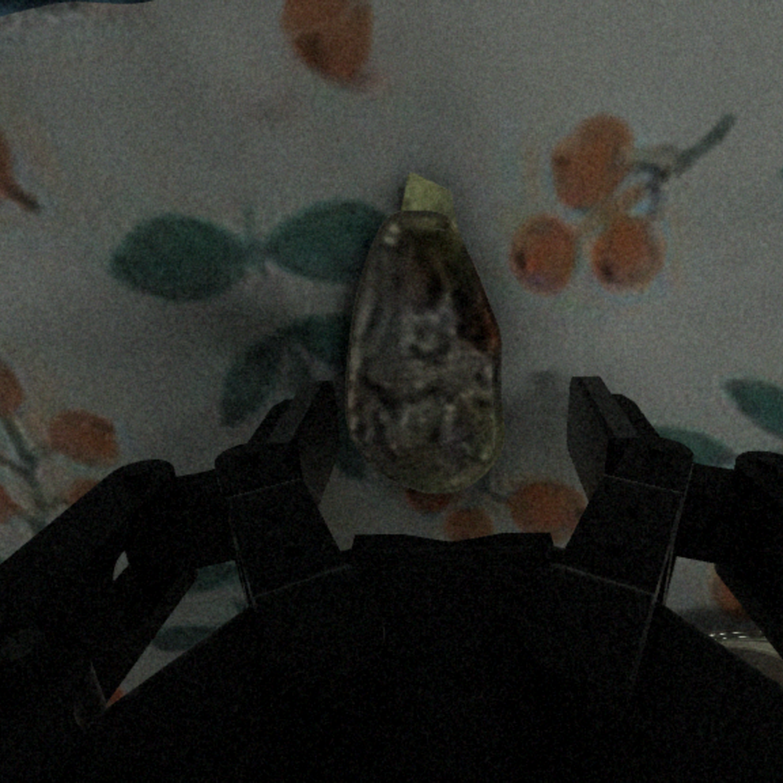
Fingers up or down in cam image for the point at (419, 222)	Up.
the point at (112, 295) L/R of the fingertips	Left.
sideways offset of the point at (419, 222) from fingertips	Left: 0.8 centimeters.
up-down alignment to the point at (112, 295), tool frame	Up: 2.8 centimeters.
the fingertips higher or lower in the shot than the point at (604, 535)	Higher.
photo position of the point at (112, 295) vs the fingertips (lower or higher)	Higher.
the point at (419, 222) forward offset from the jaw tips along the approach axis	0.6 centimeters.
